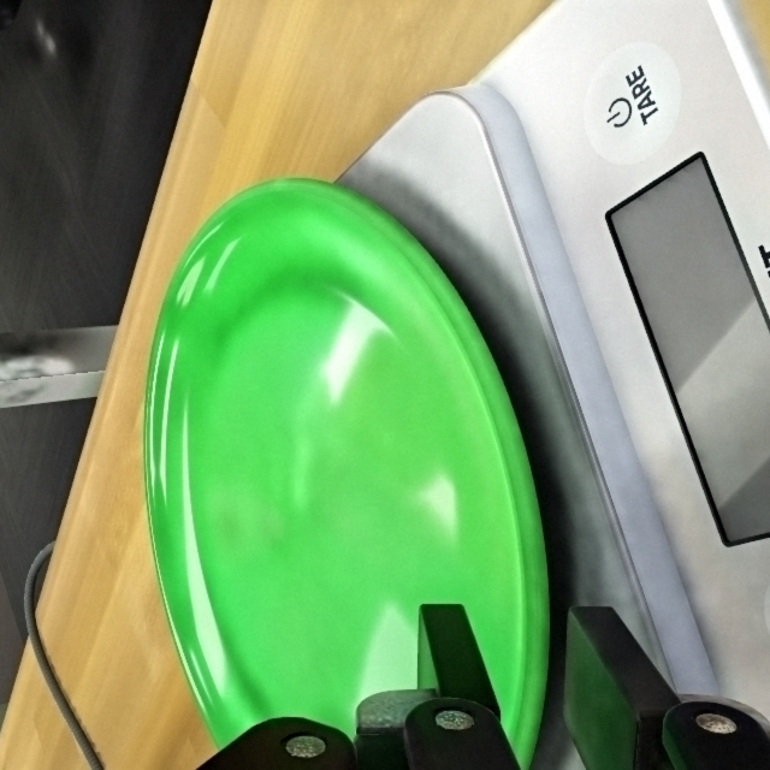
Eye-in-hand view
fingertip-to-pixel (412, 347) lateral offset	1.4 cm left
TCP lateral offset to pixel (323, 373)	3.3 cm left
gap fingertips pixel (191, 295)	15.7 cm
pixel (412, 347) along-axis offset from the jaw tips	5.3 cm
range to pixel (323, 373)	23.4 cm
vertical TCP jog to pixel (323, 373) in wrist frame	3.7 cm up
